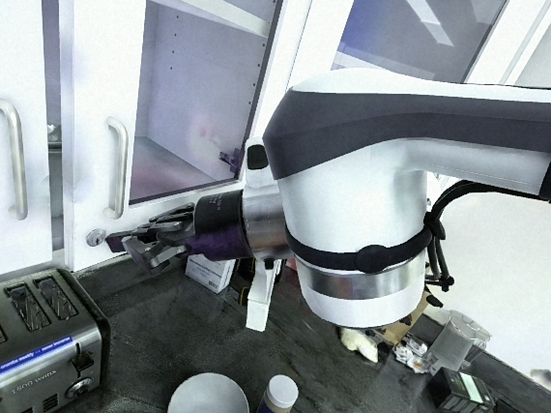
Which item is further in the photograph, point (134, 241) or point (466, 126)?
point (134, 241)

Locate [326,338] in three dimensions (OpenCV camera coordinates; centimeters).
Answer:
(17.0, 43.9, 100.4)

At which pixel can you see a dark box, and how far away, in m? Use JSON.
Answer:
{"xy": [458, 398], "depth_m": 0.839}

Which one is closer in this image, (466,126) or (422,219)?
(466,126)

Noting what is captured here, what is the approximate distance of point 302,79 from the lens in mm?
551

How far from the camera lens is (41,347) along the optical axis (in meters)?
0.541

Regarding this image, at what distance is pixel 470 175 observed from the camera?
0.131m

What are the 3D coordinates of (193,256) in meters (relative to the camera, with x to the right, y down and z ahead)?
(-0.275, 0.172, 1.046)

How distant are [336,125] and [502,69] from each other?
620 millimetres

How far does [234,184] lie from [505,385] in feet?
3.748

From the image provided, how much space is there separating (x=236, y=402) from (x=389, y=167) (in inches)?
28.98

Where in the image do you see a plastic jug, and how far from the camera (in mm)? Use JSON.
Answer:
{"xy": [454, 356], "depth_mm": 971}

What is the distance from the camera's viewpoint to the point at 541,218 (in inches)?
34.84

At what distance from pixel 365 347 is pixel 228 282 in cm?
51.2

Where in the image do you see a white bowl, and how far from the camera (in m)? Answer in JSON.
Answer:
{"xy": [206, 412], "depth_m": 0.687}

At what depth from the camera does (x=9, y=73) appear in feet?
0.866

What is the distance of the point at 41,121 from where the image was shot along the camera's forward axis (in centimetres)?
29.5

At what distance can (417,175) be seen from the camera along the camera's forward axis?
17.1cm

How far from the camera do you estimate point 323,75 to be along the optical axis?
0.178m

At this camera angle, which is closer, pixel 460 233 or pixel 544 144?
pixel 544 144
